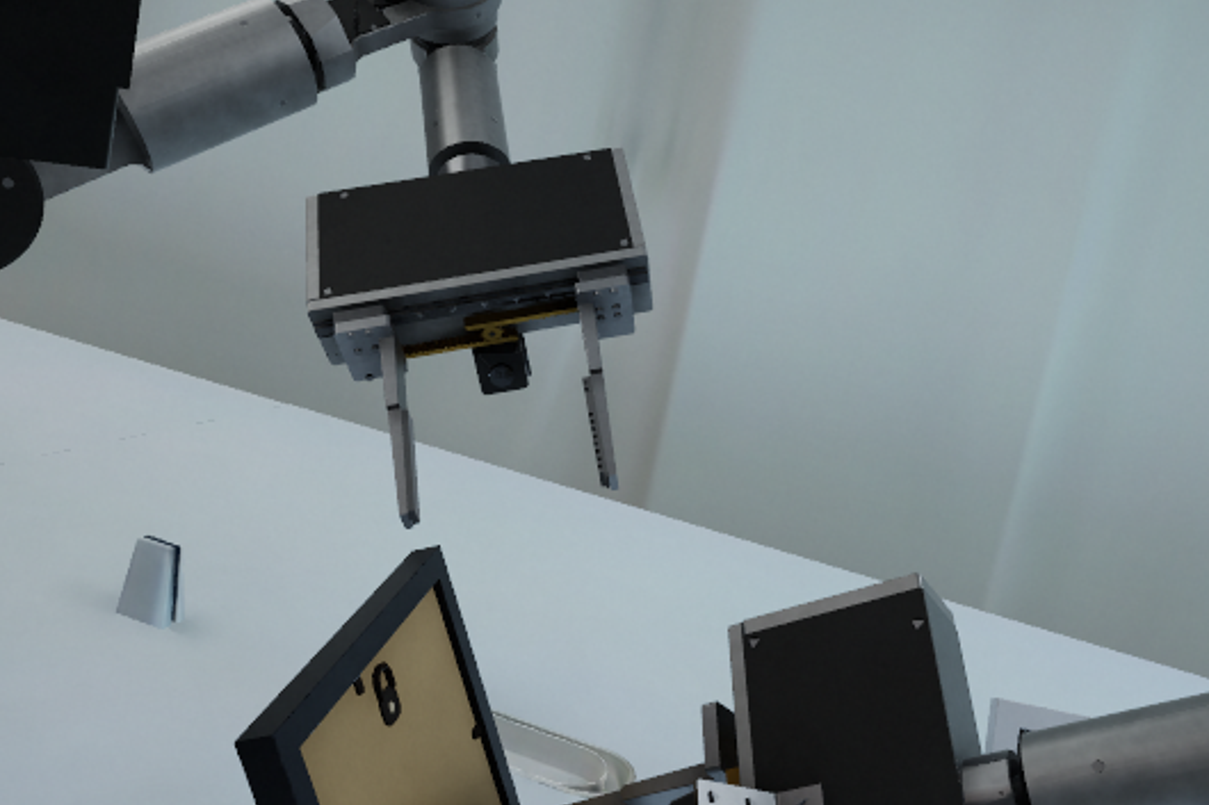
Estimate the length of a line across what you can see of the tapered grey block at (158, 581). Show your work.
Actual span ≈ 6.4 cm
Edge pixels: (146, 624), (171, 542)
Span in the image = sqrt((171 - 146)^2 + (624 - 542)^2) = 86 px
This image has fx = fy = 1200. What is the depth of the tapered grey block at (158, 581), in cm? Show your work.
Depth = focal length * actual span / span in the image = 1200 * 6.4 / 86 = 89.3 cm
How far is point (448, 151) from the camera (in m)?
0.628
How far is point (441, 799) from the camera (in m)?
0.451
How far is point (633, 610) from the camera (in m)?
1.131
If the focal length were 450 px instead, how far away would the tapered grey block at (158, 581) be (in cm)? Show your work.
Depth = focal length * actual span / span in the image = 450 * 6.4 / 86 = 33.5 cm
